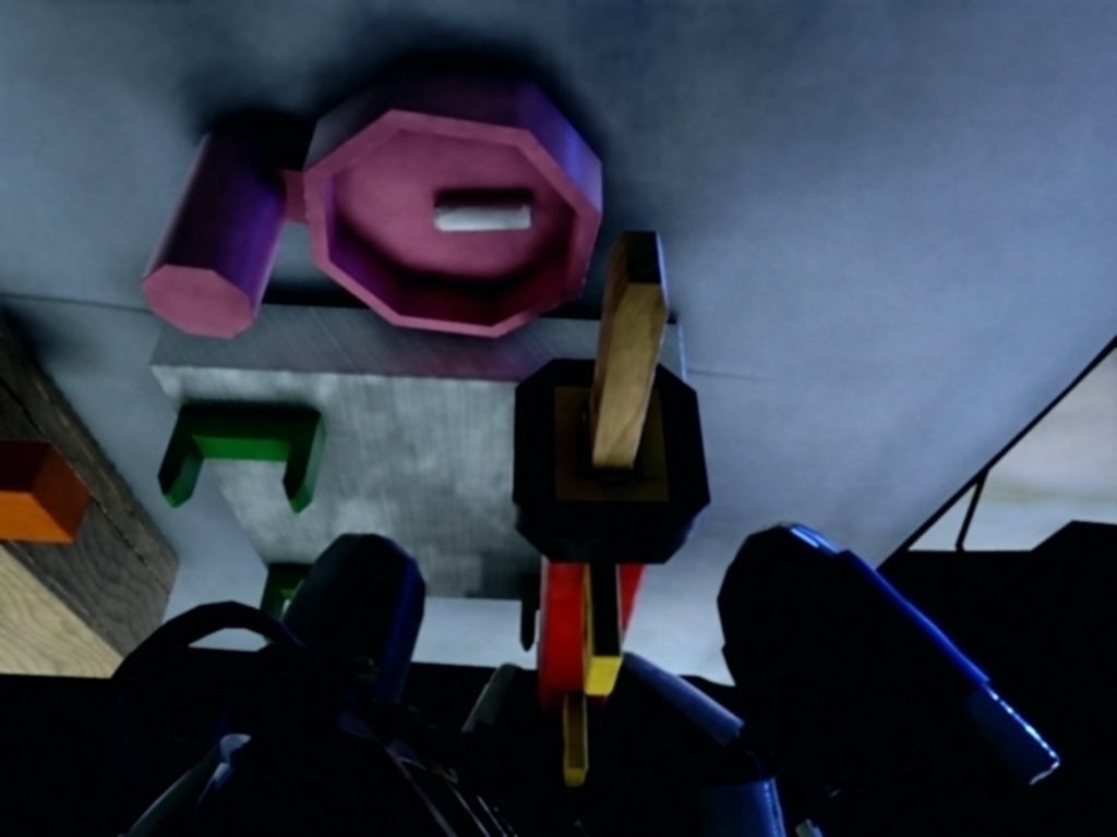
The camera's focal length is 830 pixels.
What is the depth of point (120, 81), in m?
0.155
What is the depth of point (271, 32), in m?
0.146
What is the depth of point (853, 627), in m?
0.120
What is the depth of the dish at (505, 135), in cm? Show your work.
Physical size ≈ 7.7 cm
Edge pixels: (176, 197), (600, 196)
Size in the image = √((600 − 176)² + (197 − 196)²) = 424 px
Depth = focal length × physical size ÷ size in the image = 830 × 7.7 ÷ 424 = 15.1 cm
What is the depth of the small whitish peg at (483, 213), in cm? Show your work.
Physical size ≈ 2.0 cm
Edge pixels: (433, 215), (532, 212)
Size in the image = √((532 − 433)² + (215 − 212)²) = 99 px
Depth = focal length × physical size ÷ size in the image = 830 × 2.0 ÷ 99 = 16.8 cm
